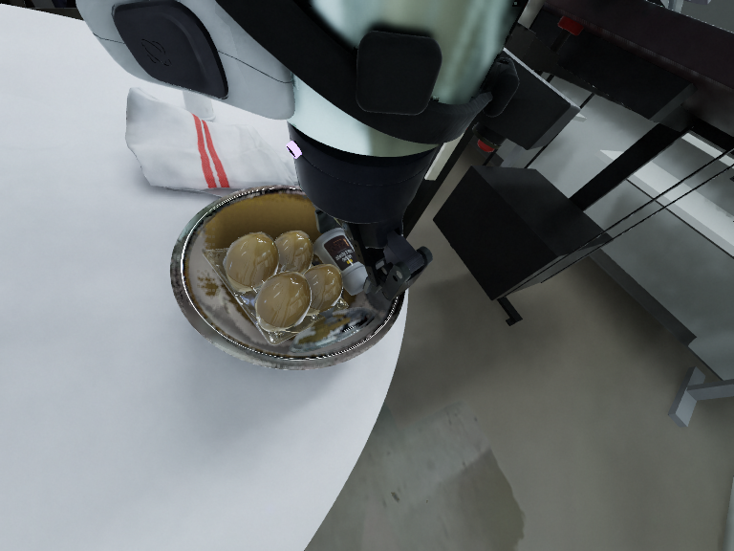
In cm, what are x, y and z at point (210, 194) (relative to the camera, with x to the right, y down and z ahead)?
(-21.0, -10.9, 32.6)

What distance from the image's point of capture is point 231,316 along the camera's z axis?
0.22 m

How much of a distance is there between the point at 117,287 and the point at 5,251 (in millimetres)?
95

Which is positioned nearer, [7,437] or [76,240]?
[7,437]

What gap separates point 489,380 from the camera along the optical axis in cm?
115.2

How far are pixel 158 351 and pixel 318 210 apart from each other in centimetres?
18.8

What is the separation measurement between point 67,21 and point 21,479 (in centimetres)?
74.2

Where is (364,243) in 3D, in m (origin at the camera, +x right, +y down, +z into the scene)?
(-0.002, -0.023, 0.174)

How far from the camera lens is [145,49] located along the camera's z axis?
0.07 meters

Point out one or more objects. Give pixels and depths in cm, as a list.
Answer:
- red striped towel (166,159): 29.1 cm

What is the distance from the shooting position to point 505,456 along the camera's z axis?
0.97m

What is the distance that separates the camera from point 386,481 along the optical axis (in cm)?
81.1

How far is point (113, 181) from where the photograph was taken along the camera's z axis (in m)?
0.29

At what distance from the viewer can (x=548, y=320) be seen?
4.991 ft

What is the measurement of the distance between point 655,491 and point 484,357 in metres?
0.91

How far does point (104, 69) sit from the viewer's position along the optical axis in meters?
0.40

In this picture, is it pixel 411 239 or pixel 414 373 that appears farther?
pixel 411 239

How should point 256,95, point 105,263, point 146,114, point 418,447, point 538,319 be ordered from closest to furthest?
point 256,95 < point 105,263 < point 146,114 < point 418,447 < point 538,319
